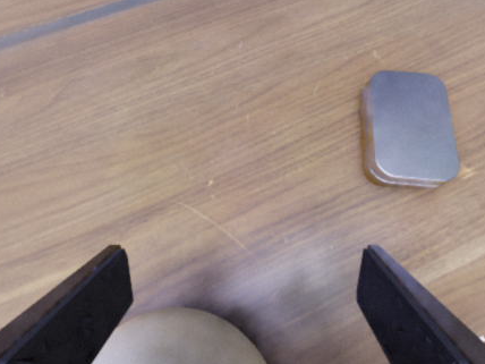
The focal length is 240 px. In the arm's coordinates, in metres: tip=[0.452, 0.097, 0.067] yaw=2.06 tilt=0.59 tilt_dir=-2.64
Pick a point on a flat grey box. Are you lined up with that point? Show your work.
Flat grey box: pixel (393, 123)
Spot straight below the gripper: (251, 269)
Offset right in the image ≈ 0.108 m
Offset up in the image ≈ 0.105 m
Image right, in the arm's axes = (cos(yaw), sin(yaw)) = (cos(2.06), sin(2.06)) = (-0.470, 0.883)
Image up, in the arm's axes = (-sin(yaw), cos(yaw)) = (-0.883, -0.470)
Move = offset right · image right + offset up · image up = 0.108 · (-0.470, 0.883) + 0.105 · (-0.883, -0.470) = (-0.143, 0.046) m
New position = tip + move = (0.452, 0.097) + (-0.143, 0.046) = (0.309, 0.143) m
Distance to move = √((-0.143)² + 0.046²) = 0.150 m
Lined up (within 0.02 m)? 0.150 ≥ 0.02, so no
